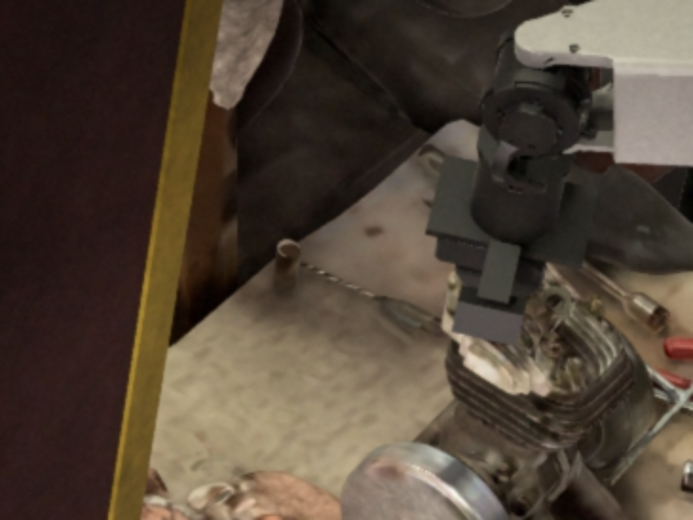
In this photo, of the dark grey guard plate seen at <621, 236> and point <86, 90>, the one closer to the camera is point <86, 90>.
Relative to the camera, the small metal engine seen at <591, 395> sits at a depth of two hundred ninety-eight centimetres.
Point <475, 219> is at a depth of two hundred eighty-eight centimetres.
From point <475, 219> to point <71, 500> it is sixty centimetres.
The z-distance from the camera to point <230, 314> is three hundred twenty-five centimetres.
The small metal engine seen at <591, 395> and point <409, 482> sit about thirteen centimetres from each other.
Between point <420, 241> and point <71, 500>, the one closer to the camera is point <71, 500>.
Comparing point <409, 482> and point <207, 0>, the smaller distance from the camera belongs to point <207, 0>.
